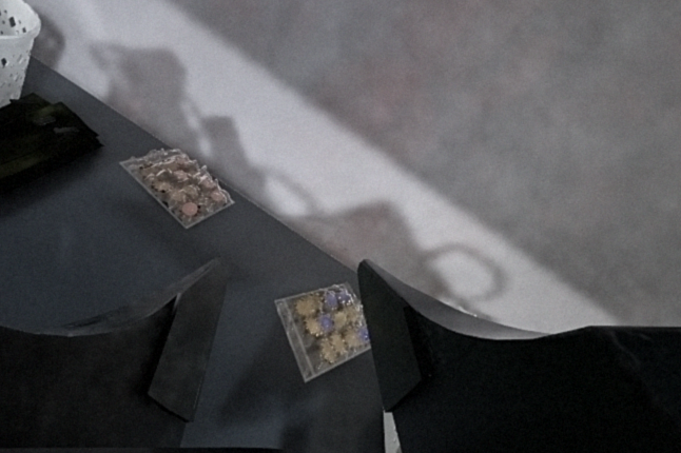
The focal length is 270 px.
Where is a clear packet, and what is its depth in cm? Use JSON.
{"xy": [199, 188], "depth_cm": 24.1}
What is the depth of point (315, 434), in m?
0.169
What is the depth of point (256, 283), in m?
0.220
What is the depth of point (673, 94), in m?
0.167
